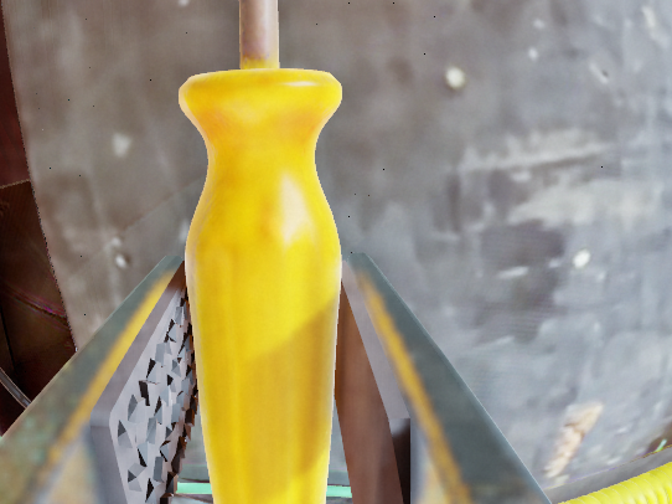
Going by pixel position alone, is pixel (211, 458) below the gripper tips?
yes
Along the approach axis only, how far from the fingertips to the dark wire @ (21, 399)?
1 in
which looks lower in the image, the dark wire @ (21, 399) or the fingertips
the dark wire @ (21, 399)
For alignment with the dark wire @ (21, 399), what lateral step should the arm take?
left by 3 in
